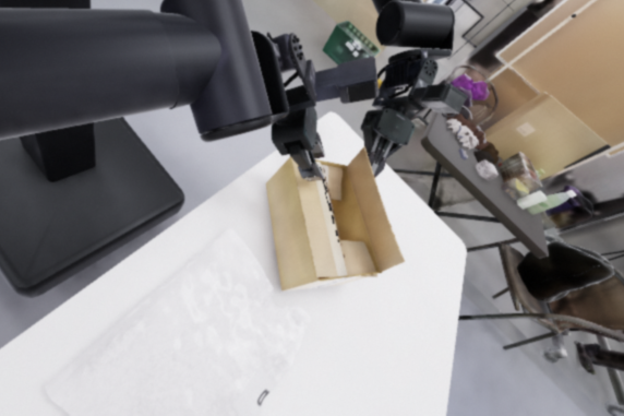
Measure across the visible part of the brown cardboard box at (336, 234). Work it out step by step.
Physical size: about 23.2 cm
Opposite edges: (325, 161), (344, 283)
Size in pixels = sqrt((344 - 325)^2 + (283 - 161)^2) = 123 px
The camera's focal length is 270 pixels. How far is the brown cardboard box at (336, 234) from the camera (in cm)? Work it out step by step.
Depth = focal length * physical size / size in pixels = 270 * 23.2 / 123 = 50.9 cm
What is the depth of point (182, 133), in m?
1.553
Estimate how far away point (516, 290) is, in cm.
153.1
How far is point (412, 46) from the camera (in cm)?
52.7
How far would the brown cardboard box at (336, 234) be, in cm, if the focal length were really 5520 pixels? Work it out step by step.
Depth = focal length * physical size / size in pixels = 5520 * 23.2 / 123 = 1041.2 cm
